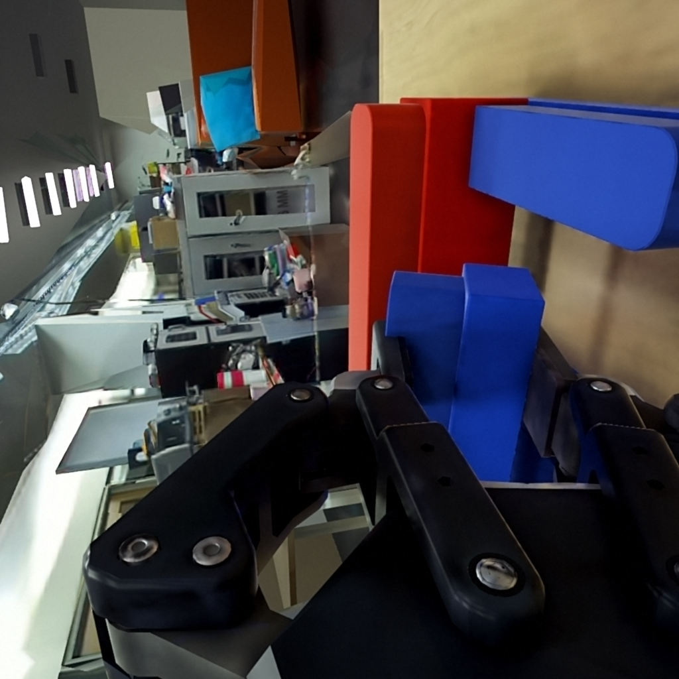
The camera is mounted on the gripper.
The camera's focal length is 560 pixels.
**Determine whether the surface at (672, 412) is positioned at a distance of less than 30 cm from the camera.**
Yes

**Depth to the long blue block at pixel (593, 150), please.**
14.2 cm

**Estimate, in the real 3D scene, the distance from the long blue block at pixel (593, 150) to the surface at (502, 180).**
4.4 cm

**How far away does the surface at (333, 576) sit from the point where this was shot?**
8.0 cm

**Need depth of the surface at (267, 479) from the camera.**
10.2 cm

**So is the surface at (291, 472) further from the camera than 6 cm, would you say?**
Yes

